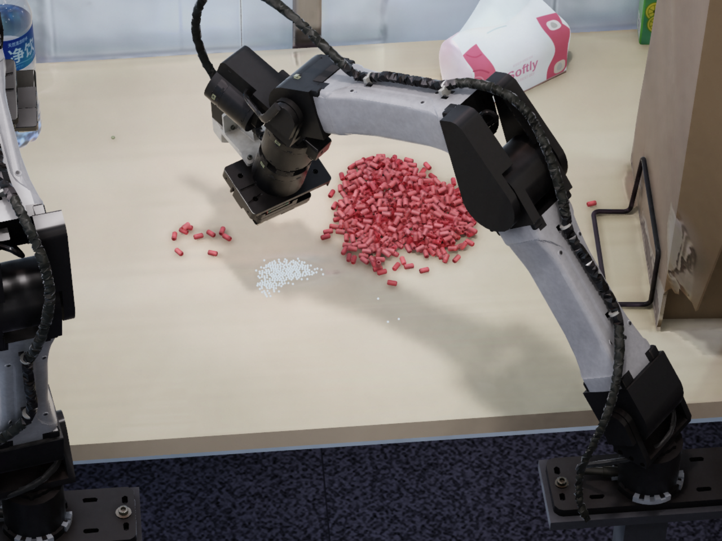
Along the camera's viewing axis, the spot at pixel <262, 76> is 2.70 m out.
From the camera's viewpoint, the closer of the spot at pixel <707, 338> and the spot at pixel <237, 539> is the spot at pixel <707, 338>.
Looking through the camera, the spot at pixel <368, 195> is about 2.97 m away.
From the lens, the spot at pixel <191, 390> is about 2.77 m away.
